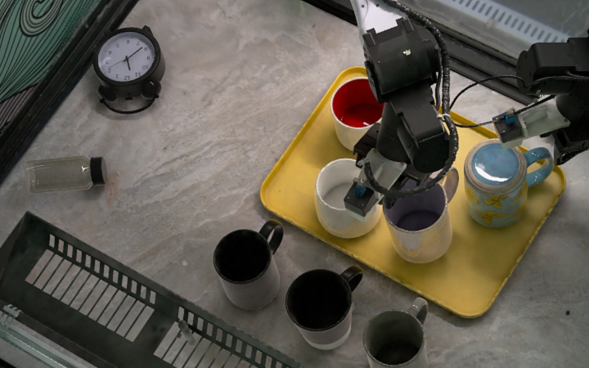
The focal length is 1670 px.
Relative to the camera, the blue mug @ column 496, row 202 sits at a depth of 2.27m.
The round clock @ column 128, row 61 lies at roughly 2.50m from the camera.
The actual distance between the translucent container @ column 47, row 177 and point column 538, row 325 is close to 0.73m.
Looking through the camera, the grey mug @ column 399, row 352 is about 2.28m away.
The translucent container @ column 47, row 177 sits 2.43m from the camera.
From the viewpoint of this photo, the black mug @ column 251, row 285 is 2.27m away.
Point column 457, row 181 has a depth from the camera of 2.30m.
